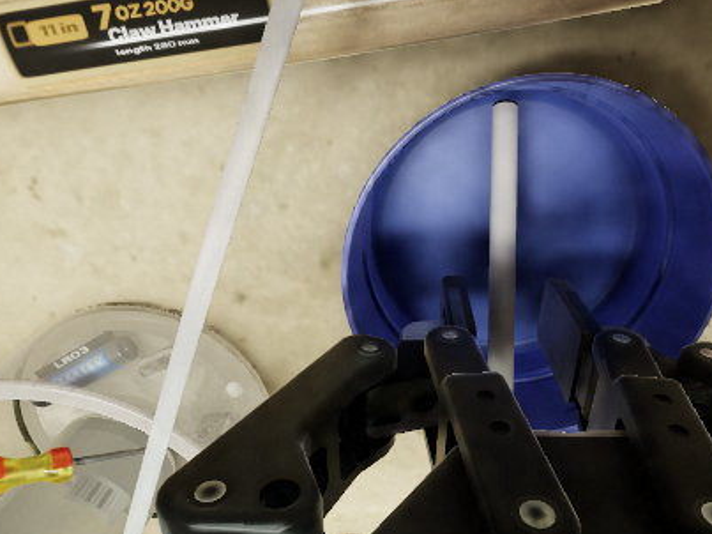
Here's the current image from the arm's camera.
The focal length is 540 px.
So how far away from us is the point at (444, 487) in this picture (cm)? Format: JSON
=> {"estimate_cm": 8.1}
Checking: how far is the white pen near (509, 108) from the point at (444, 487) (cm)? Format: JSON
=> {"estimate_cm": 12.3}
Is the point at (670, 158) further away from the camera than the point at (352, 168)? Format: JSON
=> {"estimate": false}
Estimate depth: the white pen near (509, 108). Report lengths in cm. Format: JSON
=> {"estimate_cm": 16.5}
